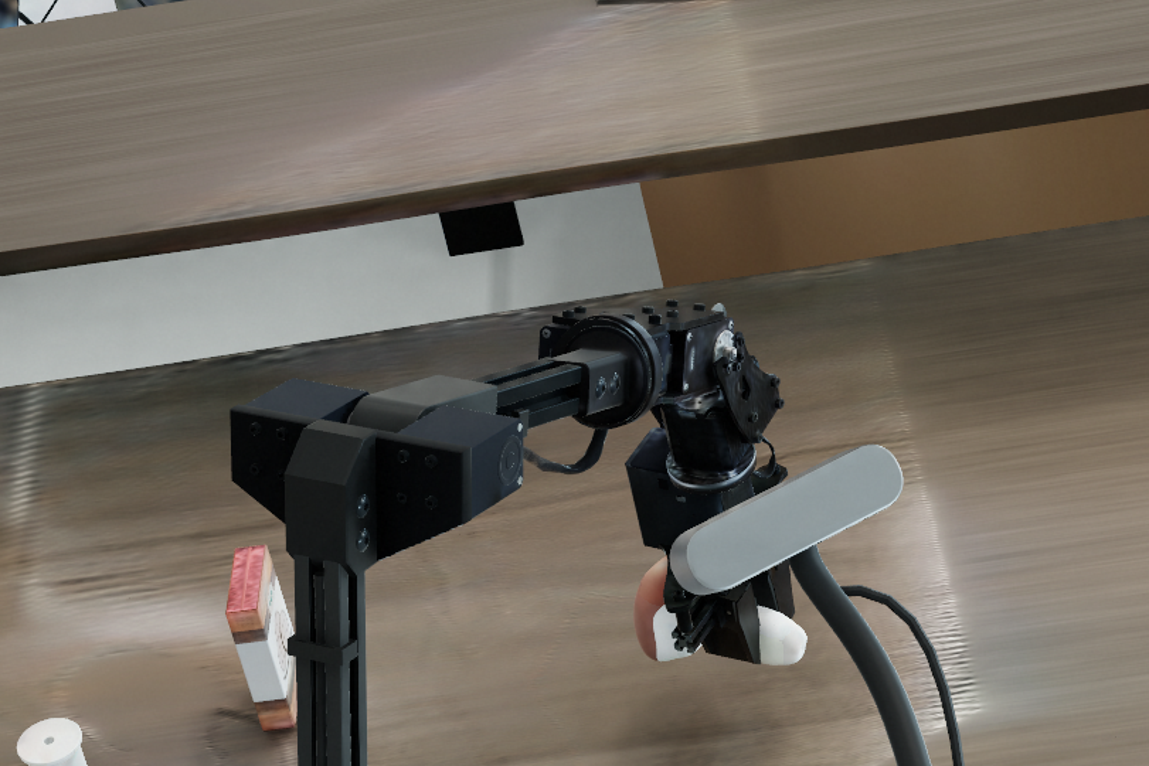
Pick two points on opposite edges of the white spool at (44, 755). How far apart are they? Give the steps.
True size: about 2.7 cm
Edges: (22, 761), (80, 748)
Apparent size = sqrt((80 - 22)^2 + (761 - 748)^2) = 59 px
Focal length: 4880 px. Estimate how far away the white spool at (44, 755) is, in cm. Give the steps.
Distance from the camera = focal length * true size / apparent size = 4880 * 2.7 / 59 = 223.3 cm
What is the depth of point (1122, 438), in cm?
234.1
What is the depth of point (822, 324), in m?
2.452
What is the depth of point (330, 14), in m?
2.496
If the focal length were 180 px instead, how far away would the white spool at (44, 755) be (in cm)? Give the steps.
Distance from the camera = focal length * true size / apparent size = 180 * 2.7 / 59 = 8.2 cm
